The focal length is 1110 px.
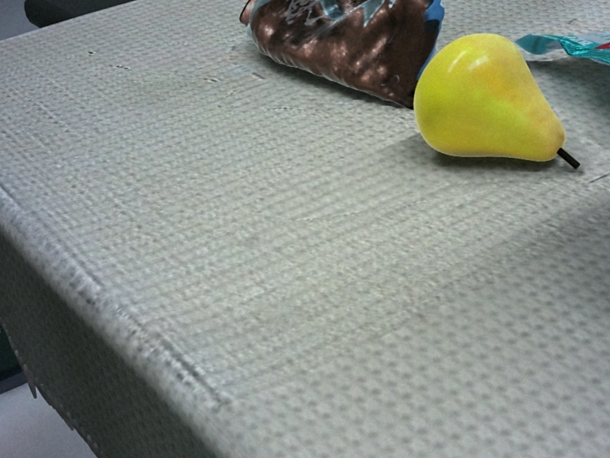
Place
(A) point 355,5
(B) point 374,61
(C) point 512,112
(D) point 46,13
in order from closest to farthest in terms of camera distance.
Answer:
(C) point 512,112 < (B) point 374,61 < (A) point 355,5 < (D) point 46,13

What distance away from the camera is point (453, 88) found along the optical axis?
0.618 m

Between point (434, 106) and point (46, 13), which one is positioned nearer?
point (434, 106)

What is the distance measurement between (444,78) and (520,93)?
0.143 ft

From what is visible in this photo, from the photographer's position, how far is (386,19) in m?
0.745

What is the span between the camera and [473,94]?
616 millimetres

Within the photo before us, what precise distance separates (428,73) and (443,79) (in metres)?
0.015

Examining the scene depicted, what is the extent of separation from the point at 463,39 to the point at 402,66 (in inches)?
4.58

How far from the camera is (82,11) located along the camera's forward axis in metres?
1.912

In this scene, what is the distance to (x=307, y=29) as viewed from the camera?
0.802m

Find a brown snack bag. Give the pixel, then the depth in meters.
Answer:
[399, 50], 0.745 meters

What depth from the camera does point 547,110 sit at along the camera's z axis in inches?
24.45

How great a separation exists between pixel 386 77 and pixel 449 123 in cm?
13.0

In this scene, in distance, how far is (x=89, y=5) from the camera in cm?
193.8

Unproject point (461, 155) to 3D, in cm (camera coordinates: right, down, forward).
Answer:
(9.2, -4.3, 64.7)

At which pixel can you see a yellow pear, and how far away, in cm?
[488,118], 61.8 cm

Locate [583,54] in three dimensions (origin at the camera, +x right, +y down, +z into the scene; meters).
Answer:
(0.173, -0.109, 0.683)

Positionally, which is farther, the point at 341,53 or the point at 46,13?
the point at 46,13

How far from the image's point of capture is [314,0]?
0.812 meters
